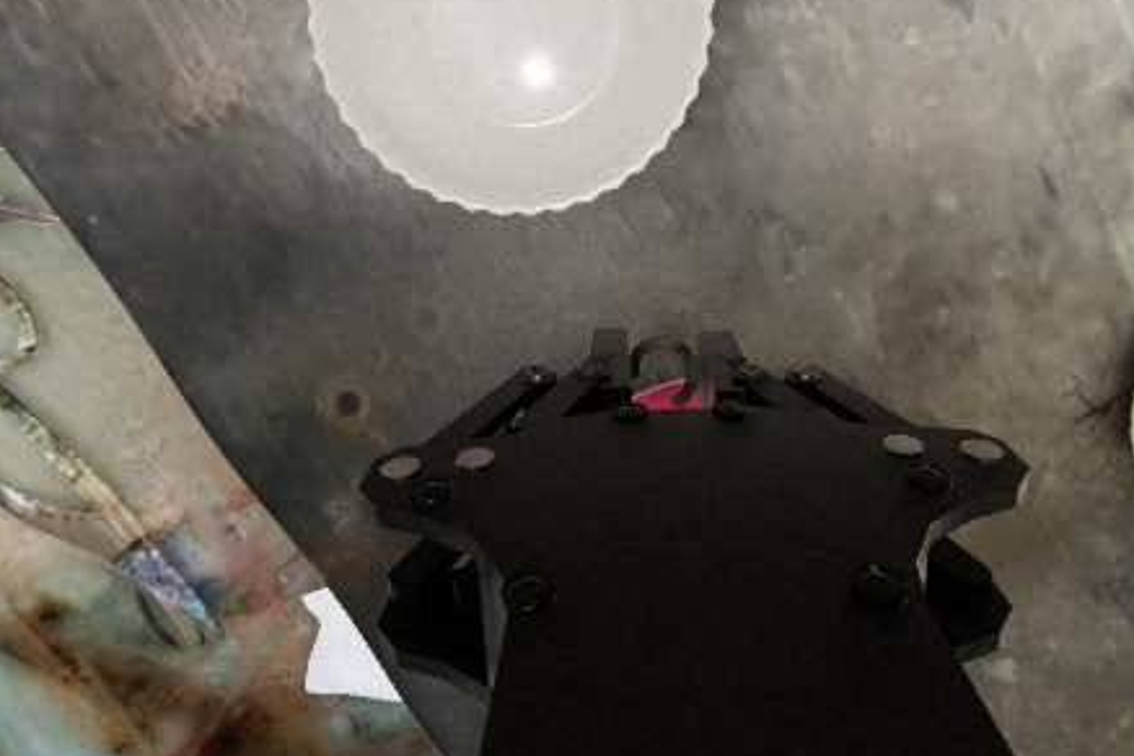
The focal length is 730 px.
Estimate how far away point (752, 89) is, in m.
0.20
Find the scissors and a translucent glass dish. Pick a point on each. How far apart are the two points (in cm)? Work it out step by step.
Scissors: pixel (151, 568), depth ≈ 31.2 cm
Translucent glass dish: pixel (480, 29), depth ≈ 19.4 cm
Difference in the image plane ≈ 25.1 cm
Depth difference = 31.2 − 19.4 = 11.8 cm
Straight-line distance = √(difference in the image plane² + depth difference²) = √(25.1² + 11.8²) = 27.7 cm
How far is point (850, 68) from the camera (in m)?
0.21
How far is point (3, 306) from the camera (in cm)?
29.6
